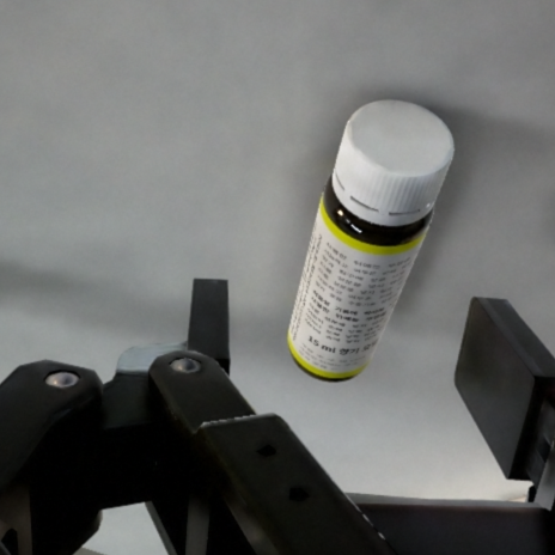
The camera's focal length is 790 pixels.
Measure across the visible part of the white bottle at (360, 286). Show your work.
True size ≈ 2.3 cm
Opposite edges: (303, 267), (397, 299)
Size in pixels = √((397 - 303)² + (299 - 267)²) = 99 px
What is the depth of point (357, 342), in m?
0.193
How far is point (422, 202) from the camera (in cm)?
15.3
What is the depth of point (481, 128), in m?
0.164
